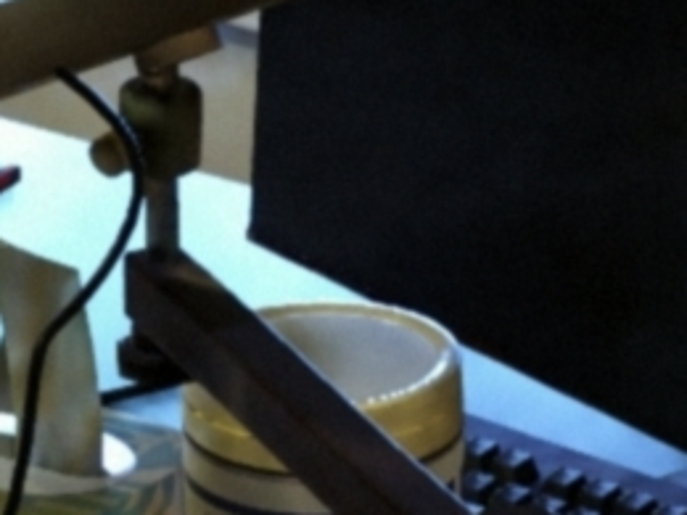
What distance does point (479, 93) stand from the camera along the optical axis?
9.275 ft

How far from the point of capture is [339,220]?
2917mm

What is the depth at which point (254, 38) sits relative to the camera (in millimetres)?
3426

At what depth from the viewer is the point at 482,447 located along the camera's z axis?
113.72 inches

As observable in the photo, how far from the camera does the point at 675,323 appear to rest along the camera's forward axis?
2.759 meters

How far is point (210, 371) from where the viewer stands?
7.003ft

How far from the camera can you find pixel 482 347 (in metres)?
2.858

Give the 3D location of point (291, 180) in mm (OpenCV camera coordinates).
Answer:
(-22, -33, 2937)

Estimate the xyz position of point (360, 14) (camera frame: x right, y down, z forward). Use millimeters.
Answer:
(7, -103, 2878)

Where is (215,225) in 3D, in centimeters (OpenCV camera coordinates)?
(-6.1, -1.5, 324.8)

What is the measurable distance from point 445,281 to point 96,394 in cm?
26.6

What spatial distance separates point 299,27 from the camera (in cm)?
291.3

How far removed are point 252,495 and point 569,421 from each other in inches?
20.10

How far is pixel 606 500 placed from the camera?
284.4 centimetres
